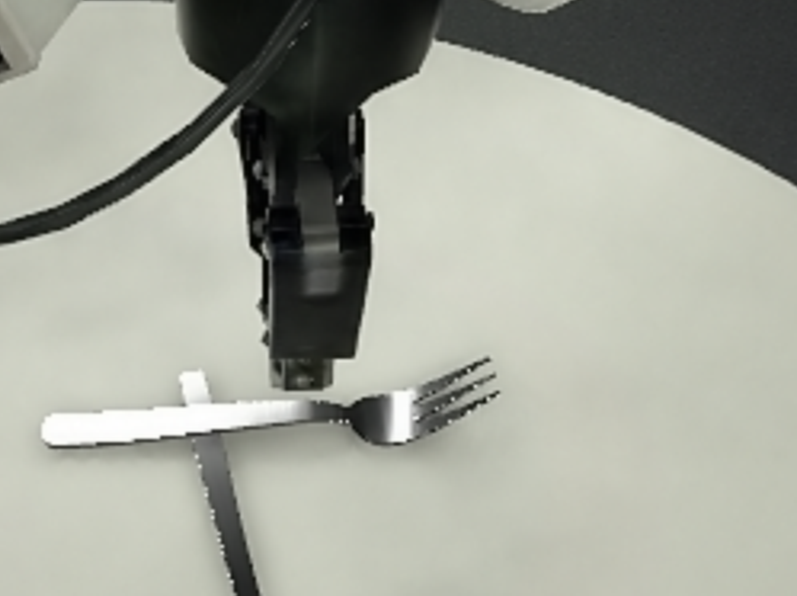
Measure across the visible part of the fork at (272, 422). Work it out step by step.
Actual size ≈ 17.1 cm
Endpoints: (82, 448), (502, 392)
Size in the image = √((502 − 82)² + (448 − 392)²) = 424 px
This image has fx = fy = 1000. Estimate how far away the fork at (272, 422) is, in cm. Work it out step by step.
Distance = focal length × actual size ÷ size in the image = 1000 × 17.1 ÷ 424 = 40.3 cm
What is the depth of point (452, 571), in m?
0.362
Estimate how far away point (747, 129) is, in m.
1.849
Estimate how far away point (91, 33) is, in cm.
60.4
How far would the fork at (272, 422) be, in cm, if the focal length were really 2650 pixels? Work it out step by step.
Distance = focal length × actual size ÷ size in the image = 2650 × 17.1 ÷ 424 = 106.9 cm
